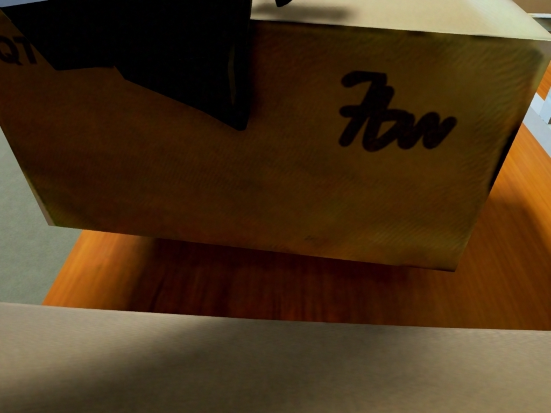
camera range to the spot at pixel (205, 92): 0.175 metres
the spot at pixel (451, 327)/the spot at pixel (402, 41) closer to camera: the spot at pixel (402, 41)
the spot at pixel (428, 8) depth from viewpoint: 0.224 metres
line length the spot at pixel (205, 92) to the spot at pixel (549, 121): 0.529 metres
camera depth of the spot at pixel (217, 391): 0.086 metres
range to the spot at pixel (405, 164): 0.245 metres
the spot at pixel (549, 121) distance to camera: 0.547 metres
